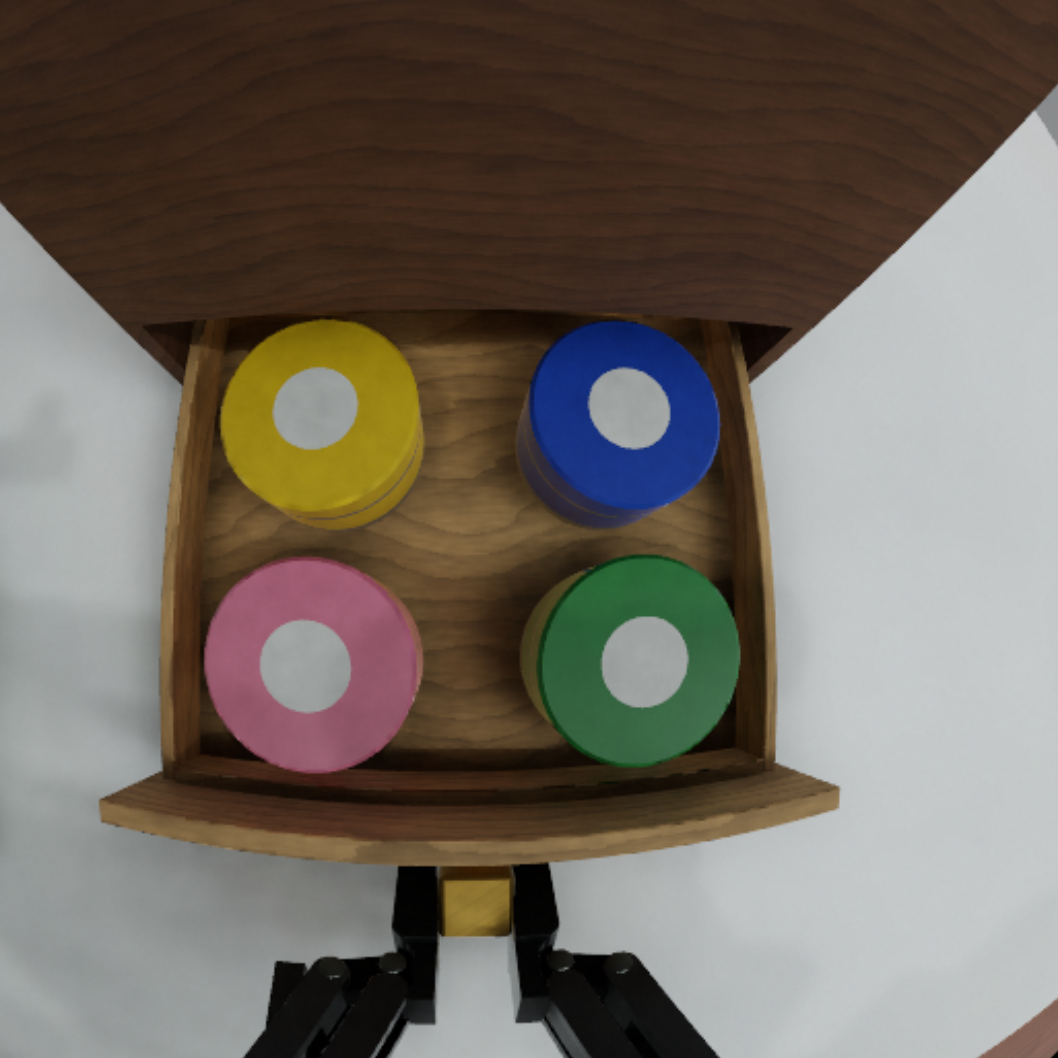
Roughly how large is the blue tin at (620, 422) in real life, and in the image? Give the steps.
Physical span ≈ 4.4 cm
Endpoints: (585, 529), (652, 328)
Span in pixels = √((652 - 585)² + (529 - 328)²) = 212 px
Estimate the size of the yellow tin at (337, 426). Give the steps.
Physical span ≈ 4.2 cm
Endpoints: (233, 374), (420, 468)
Span in pixels = √((420 - 233)² + (468 - 374)²) = 209 px
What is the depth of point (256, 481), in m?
0.099
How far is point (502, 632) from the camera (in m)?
0.119
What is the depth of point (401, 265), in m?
0.086
